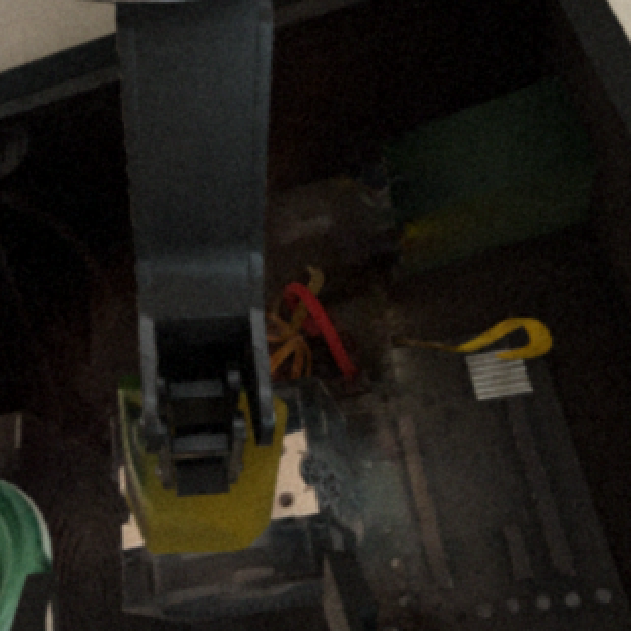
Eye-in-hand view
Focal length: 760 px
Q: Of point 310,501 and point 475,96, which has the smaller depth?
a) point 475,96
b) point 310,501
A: b
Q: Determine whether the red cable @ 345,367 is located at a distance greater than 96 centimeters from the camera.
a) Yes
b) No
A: b
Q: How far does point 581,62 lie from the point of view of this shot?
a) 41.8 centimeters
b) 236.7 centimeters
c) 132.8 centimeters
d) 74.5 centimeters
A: a
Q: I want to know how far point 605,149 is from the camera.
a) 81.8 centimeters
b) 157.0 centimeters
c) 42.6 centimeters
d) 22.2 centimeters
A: c
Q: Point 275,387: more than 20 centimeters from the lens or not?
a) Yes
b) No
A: a
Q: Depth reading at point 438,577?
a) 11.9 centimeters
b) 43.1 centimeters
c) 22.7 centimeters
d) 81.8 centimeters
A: b
